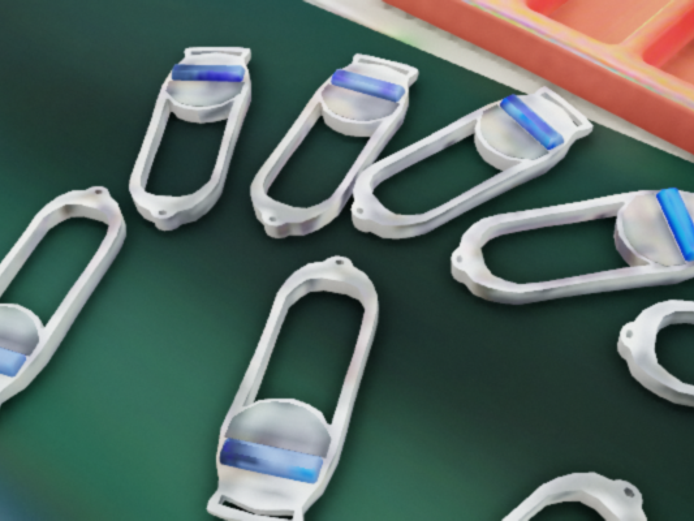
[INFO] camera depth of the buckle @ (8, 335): 0.49 m
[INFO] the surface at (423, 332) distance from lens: 0.49 m
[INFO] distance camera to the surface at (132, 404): 0.47 m
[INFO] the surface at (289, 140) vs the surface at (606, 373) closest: The surface at (606, 373)
